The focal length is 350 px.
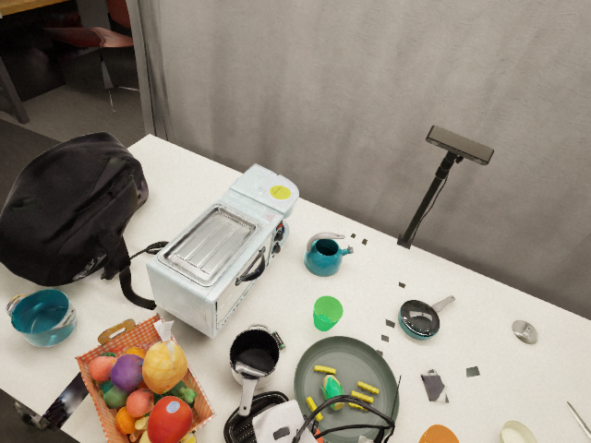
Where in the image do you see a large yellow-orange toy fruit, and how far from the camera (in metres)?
[161,367], 0.671 metres

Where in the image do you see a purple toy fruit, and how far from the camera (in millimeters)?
[122, 377], 696 millimeters

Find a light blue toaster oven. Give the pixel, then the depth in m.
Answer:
[180,298], 0.803 m

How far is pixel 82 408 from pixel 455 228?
1.495m

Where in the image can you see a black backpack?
(107, 185)

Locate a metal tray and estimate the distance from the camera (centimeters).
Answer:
(215, 242), 85.7 centimeters

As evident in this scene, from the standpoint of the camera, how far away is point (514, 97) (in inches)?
46.25

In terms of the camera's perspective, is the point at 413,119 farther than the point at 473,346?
Yes

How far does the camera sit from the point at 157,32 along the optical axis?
57.36 inches

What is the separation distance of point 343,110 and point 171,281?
1018 mm

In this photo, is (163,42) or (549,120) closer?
(549,120)

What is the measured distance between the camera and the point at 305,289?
1.033 meters

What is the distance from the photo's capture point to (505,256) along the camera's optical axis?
1616 millimetres

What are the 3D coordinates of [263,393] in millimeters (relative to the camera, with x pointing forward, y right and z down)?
(794, -72, 388)

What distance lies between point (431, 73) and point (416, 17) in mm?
194

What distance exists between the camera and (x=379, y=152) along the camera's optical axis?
1.487 m

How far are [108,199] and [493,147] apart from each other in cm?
130.7

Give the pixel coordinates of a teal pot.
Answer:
(51, 306)

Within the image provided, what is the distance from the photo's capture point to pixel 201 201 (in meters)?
1.219

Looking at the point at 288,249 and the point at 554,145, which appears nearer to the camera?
the point at 288,249

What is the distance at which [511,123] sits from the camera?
1230 mm

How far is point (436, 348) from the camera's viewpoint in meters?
0.960

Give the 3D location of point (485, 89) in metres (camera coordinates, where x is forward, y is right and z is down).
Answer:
(1.189, 0.640, -0.444)
